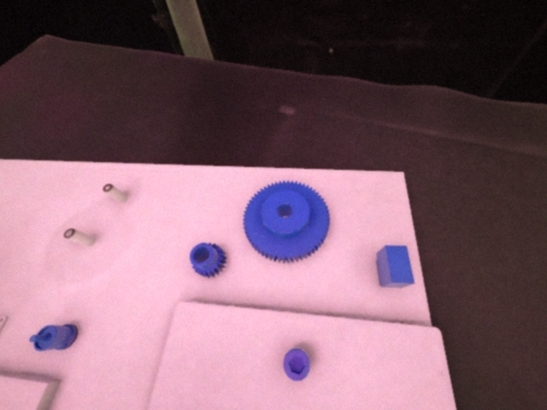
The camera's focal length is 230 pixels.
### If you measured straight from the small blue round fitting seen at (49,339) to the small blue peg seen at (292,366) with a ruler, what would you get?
14 centimeters

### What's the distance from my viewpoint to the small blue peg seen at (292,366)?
11 centimeters

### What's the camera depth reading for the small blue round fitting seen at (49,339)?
14 centimeters

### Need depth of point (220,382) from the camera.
12 centimeters

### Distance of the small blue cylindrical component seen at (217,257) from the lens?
15 centimeters

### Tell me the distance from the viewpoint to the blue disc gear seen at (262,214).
16 centimeters

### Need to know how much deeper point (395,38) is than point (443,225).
39 centimeters

